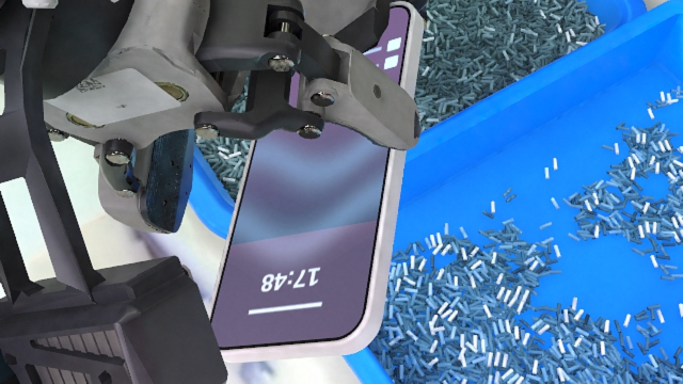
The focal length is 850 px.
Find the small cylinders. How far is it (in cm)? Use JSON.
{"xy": [456, 330], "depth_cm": 54.2}
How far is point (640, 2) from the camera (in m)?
0.67
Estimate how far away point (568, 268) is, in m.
0.57
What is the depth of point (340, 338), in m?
0.30
